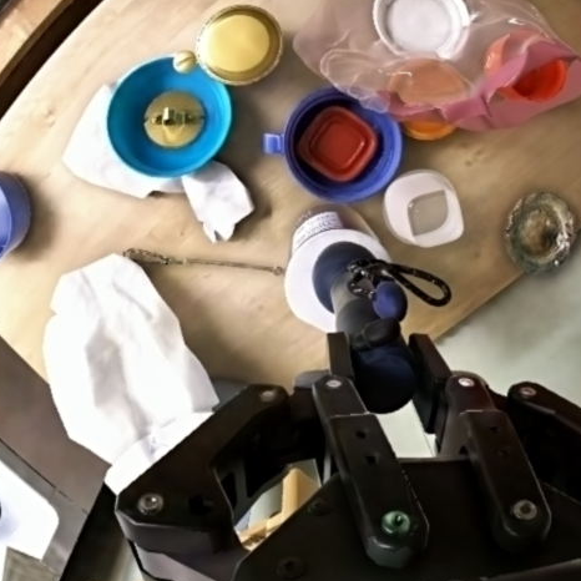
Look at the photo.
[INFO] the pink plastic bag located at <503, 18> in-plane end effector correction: right: 0.158 m, then up: 0.219 m
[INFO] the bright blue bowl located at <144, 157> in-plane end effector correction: left: 0.176 m, then up: 0.078 m
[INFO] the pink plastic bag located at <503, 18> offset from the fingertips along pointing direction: 0.246 m
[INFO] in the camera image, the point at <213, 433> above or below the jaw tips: below
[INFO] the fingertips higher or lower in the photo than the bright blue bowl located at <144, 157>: lower
